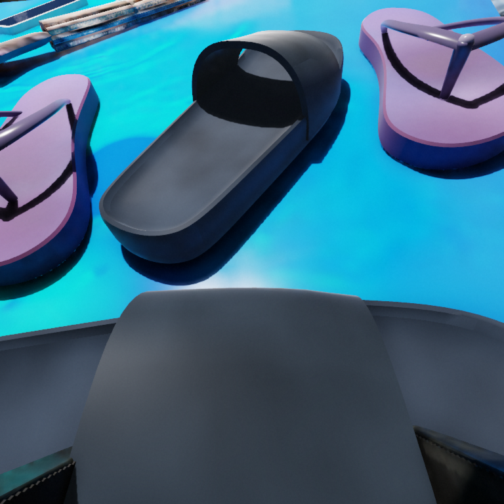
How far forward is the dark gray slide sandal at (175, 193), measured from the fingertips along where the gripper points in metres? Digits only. 0.104
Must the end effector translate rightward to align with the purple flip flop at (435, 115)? yes
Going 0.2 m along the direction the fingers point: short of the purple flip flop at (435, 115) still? no
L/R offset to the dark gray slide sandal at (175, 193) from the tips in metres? left 0.046
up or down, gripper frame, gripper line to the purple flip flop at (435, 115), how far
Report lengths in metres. up 0.131
